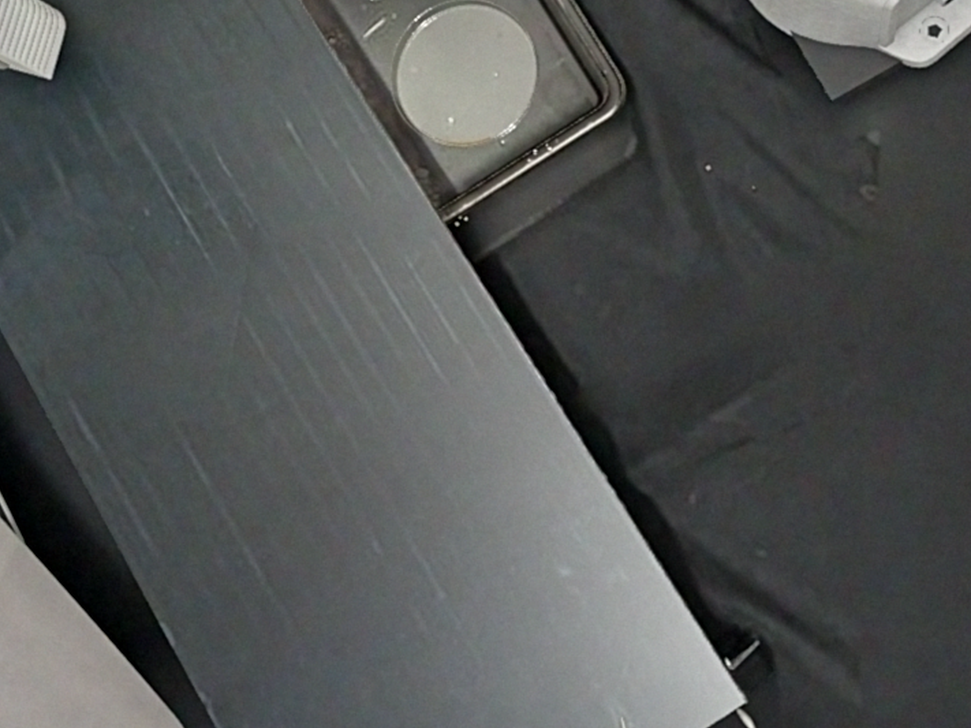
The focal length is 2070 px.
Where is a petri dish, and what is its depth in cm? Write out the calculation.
Location: (481, 49)
Endpoints: (389, 73), (539, 73)
Apparent size = 539 - 389 = 150 px
Real size ≈ 9.5 cm
Distance from the camera = focal length × real size / apparent size = 2070 × 9.5 / 150 = 131.1 cm
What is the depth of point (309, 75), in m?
1.17
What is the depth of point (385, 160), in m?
1.15
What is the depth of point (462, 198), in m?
1.25
